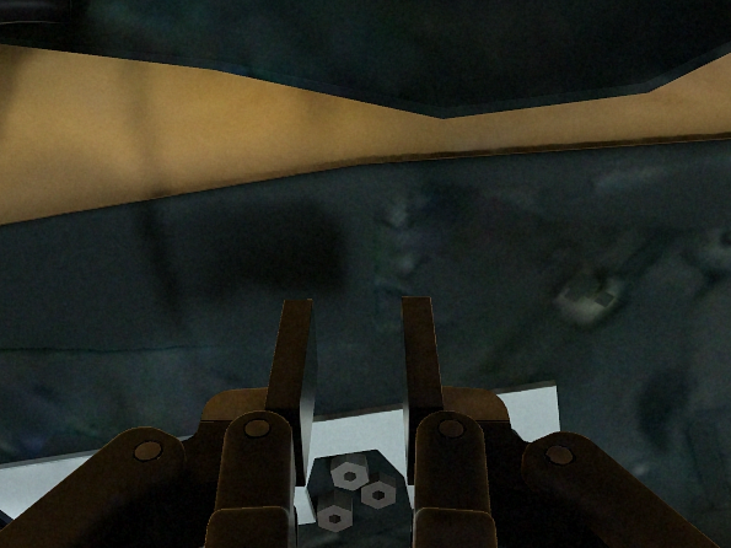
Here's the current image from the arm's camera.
the spot at [514, 54] range from camera - 18.7 centimeters
depth reading for the steel nut at [347, 477] - 27.5 centimeters
the spot at [477, 242] z distance from camera - 23.1 centimeters
